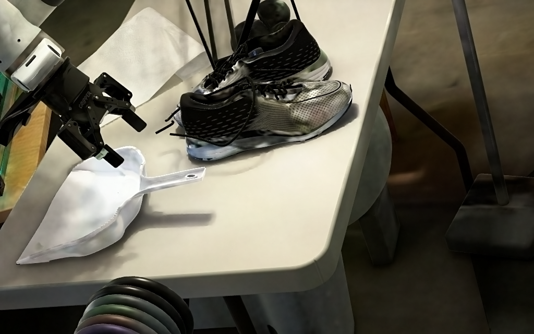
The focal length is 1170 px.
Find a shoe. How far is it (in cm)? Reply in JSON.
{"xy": [217, 130], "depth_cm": 191.2}
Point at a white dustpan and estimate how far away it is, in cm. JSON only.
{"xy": [96, 188], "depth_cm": 198.2}
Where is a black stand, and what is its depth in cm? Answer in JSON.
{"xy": [242, 40], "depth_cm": 208.8}
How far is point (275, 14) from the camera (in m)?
2.178
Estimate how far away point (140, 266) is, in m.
1.775
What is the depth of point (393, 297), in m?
2.819
